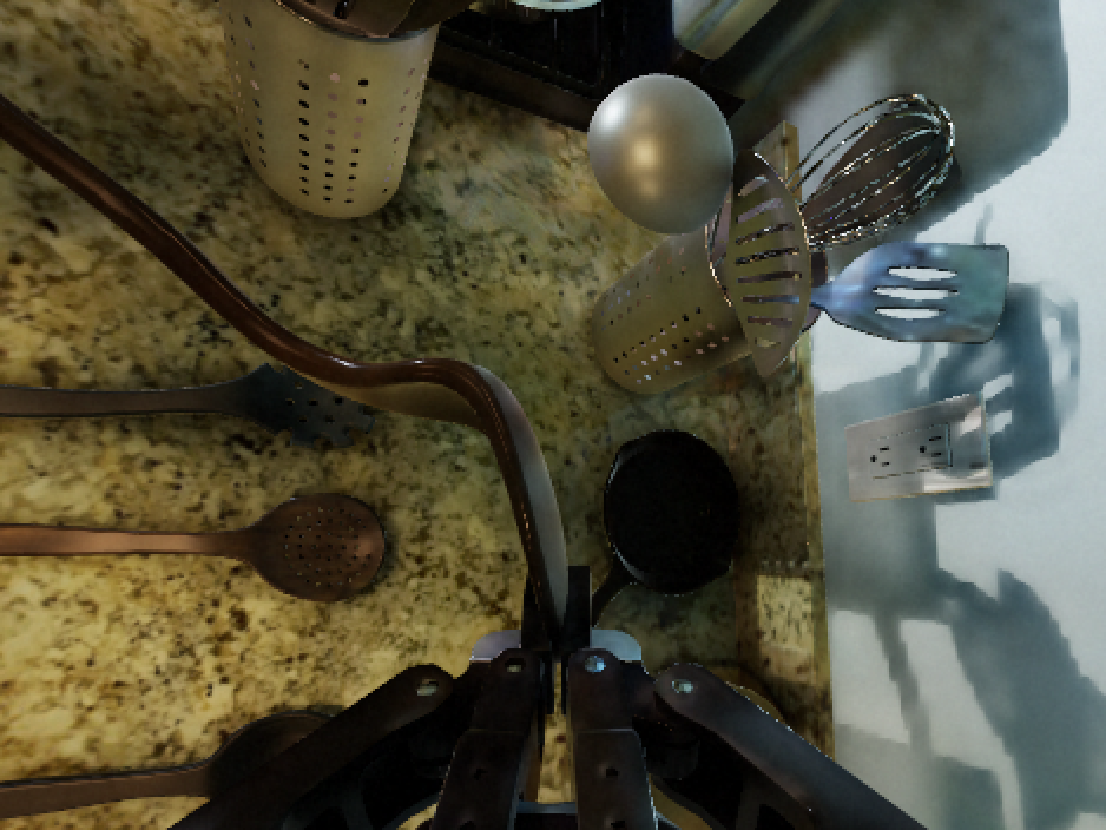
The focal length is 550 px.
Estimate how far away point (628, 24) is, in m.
0.564
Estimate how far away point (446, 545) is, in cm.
45.7
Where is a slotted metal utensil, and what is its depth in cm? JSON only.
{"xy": [769, 361], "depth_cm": 32.8}
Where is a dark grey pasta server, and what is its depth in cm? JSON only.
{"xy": [258, 392], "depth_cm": 38.9}
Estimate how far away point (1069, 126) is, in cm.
35.5
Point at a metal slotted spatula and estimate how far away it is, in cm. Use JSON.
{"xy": [975, 279], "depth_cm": 36.9}
